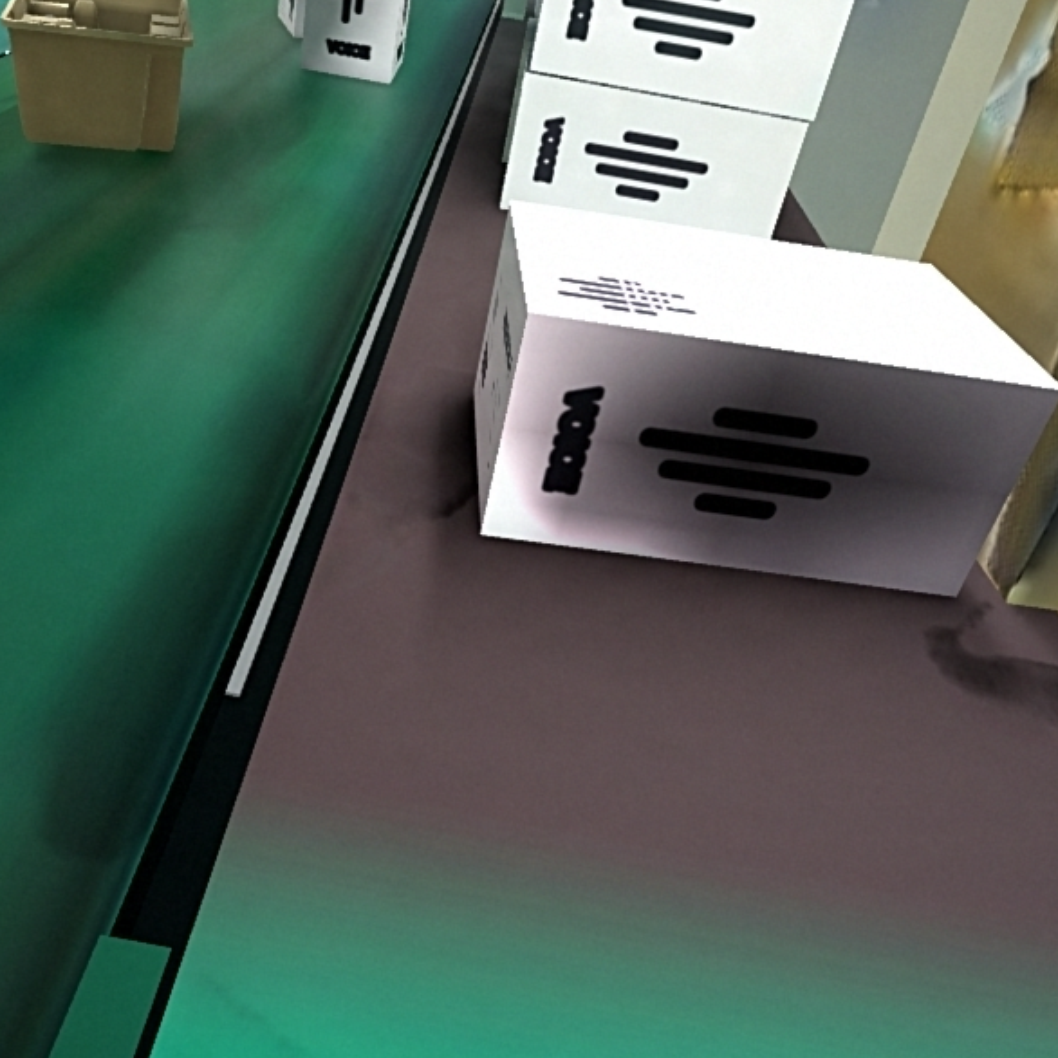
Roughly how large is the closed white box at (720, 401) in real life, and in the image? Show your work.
Real span ≈ 24.4 cm
Edge pixels: (478, 364), (1034, 449)
Span in the image = √((1034 - 478)² + (449 - 364)²) = 562 px
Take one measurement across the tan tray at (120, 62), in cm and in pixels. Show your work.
Real span ≈ 13.5 cm
Edge pixels: (12, 54), (182, 75)
Span in the image = √((182 - 12)² + (75 - 54)²) = 171 px
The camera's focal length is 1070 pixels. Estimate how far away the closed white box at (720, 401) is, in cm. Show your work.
Distance = focal length × real span / span in the image = 1070 × 24.4 / 562 = 46.5 cm
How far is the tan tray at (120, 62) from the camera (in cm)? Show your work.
Distance = focal length × real span / span in the image = 1070 × 13.5 / 171 = 84.5 cm
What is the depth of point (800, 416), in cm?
44.9
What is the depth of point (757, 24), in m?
0.803
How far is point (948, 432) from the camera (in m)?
0.452
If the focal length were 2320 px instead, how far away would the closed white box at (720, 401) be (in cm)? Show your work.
Distance = focal length × real span / span in the image = 2320 × 24.4 / 562 = 100.7 cm
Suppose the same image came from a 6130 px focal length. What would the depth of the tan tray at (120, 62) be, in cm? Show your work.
Distance = focal length × real span / span in the image = 6130 × 13.5 / 171 = 483.9 cm
